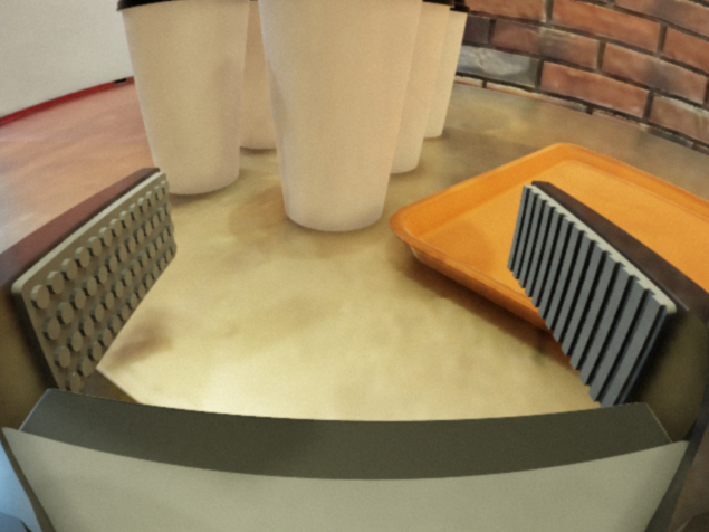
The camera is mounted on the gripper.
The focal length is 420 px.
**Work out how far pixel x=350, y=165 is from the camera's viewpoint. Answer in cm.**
about 21 cm

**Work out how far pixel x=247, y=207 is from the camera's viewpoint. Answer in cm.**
about 25 cm

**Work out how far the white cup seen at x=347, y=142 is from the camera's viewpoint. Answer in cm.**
about 20 cm

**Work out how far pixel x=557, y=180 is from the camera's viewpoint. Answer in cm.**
about 33 cm

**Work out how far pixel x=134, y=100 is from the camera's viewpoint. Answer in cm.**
about 57 cm

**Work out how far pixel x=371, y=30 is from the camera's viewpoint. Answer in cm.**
about 17 cm

